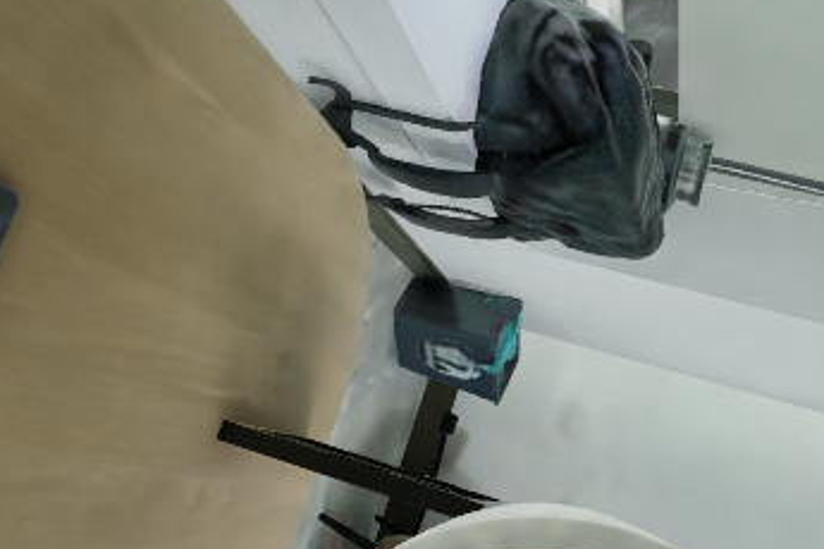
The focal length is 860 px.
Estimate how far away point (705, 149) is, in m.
1.460
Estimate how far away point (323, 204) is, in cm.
68.9
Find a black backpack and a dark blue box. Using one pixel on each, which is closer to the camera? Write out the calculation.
Black backpack: pixel (586, 144), depth ≈ 101.5 cm
Dark blue box: pixel (457, 330), depth ≈ 209.7 cm
Depths: 101.5 < 209.7
Closer to the camera: black backpack
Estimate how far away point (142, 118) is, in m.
0.462
